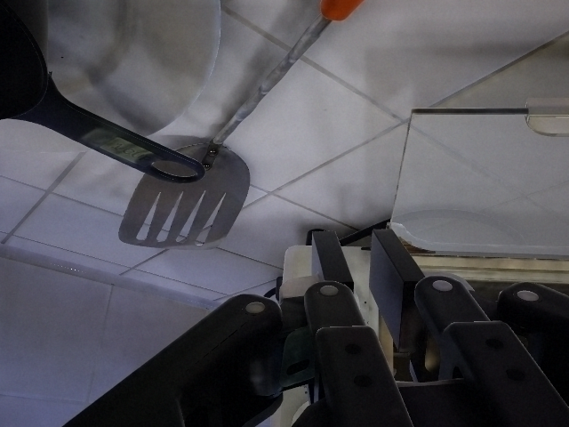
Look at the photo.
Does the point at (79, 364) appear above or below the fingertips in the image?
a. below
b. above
a.
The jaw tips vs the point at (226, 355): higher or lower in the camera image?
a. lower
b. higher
b.
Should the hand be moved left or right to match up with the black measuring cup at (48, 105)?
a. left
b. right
a.
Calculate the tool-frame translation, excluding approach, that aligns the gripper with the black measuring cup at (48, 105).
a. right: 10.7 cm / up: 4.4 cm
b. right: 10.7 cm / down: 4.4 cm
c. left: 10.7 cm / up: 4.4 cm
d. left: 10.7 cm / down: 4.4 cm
c.
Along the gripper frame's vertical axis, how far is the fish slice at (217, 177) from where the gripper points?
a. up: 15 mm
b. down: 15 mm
b.
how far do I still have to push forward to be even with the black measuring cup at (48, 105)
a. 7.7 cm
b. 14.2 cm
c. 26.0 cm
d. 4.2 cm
d.
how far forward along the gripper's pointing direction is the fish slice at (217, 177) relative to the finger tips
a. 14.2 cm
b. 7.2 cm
a.
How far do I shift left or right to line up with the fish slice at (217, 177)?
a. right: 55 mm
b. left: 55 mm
b.
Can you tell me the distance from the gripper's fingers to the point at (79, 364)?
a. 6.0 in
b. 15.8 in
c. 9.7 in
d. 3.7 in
b.
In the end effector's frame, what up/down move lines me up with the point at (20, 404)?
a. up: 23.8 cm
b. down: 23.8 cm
b.
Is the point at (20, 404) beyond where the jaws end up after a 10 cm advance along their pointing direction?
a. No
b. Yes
b.
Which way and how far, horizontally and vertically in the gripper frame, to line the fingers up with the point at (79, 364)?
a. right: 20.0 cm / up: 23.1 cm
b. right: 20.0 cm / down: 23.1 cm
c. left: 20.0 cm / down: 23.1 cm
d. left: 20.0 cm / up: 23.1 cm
c.
